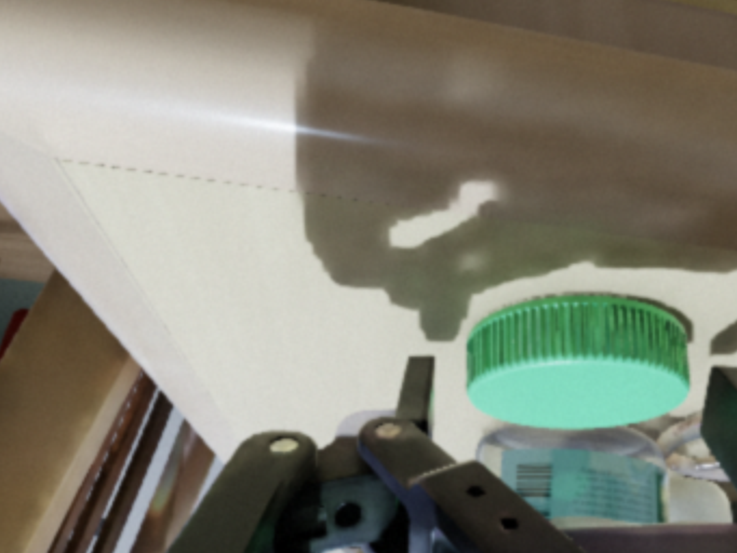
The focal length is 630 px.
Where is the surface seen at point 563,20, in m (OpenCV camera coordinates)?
(0.056, -0.072, 0.174)

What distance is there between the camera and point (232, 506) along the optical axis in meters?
0.099

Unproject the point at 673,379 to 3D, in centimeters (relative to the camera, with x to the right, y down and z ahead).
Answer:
(7.4, 2.5, 13.9)

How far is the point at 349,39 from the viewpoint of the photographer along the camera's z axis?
0.350 ft

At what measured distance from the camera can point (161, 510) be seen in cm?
62.6

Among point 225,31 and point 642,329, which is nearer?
point 225,31

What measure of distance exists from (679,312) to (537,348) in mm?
39

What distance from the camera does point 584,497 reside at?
7.98 inches

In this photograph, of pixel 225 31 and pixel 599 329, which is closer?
pixel 225 31

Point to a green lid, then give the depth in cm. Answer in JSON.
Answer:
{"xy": [612, 342], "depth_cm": 13.6}

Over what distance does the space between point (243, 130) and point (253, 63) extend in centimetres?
1.1

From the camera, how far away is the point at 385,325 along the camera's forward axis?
0.562 ft

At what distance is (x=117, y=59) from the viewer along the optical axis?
0.350ft

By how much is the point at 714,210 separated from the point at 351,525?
0.298 feet

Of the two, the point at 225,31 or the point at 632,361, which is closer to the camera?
the point at 225,31

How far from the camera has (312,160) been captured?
0.114 meters

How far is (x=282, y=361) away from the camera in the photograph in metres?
0.204

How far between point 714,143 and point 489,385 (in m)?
0.079
